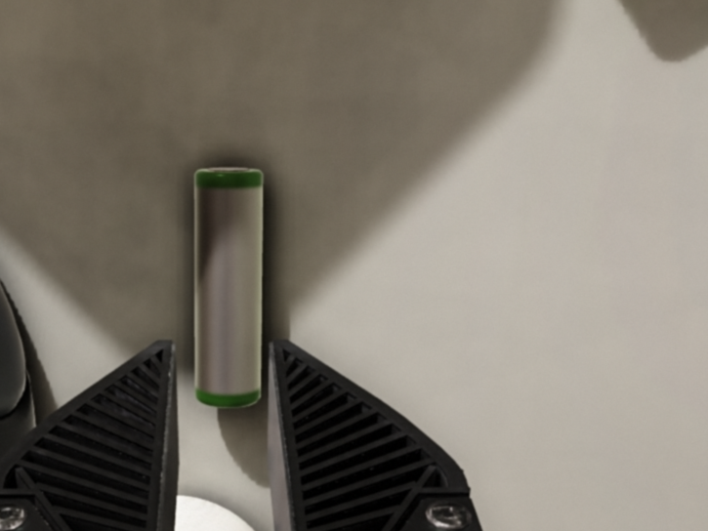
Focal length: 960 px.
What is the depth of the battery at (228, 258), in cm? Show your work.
Actual size: about 4.9 cm
Edges: (228, 167), (228, 407)
Apparent size = 407 - 167 = 240 px
Depth = focal length * actual size / apparent size = 960 * 4.9 / 240 = 19.6 cm
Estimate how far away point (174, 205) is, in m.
0.208
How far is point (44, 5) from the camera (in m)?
0.207
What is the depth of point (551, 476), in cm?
20.0
